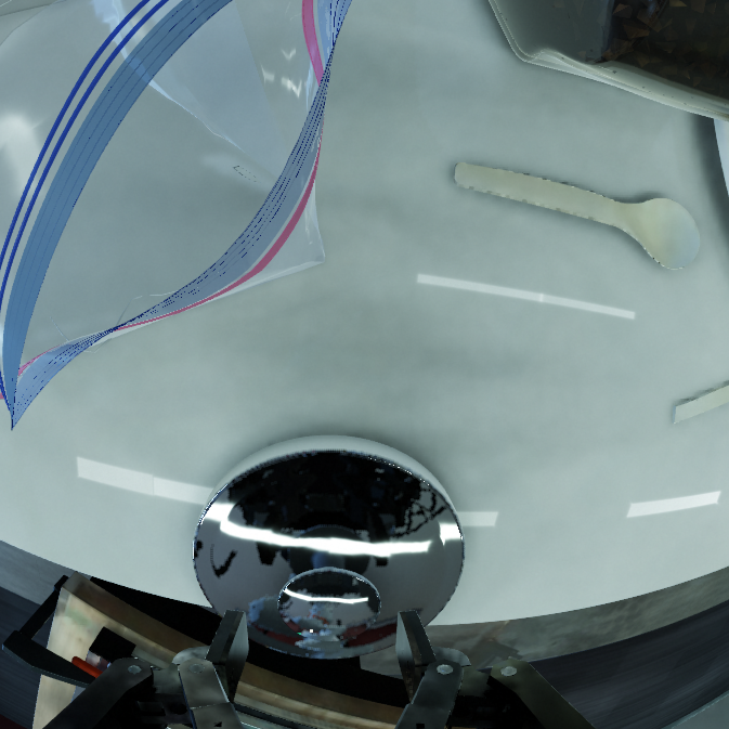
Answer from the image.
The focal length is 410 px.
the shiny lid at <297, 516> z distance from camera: 16.1 cm
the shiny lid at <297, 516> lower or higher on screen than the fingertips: higher
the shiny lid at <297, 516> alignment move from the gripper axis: 1.1 cm left and 4.5 cm up
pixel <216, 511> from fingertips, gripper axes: 4.6 cm left, 4.5 cm up and 1.8 cm forward
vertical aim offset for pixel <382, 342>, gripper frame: 11.8 cm up
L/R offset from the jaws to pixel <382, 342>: 2.5 cm right
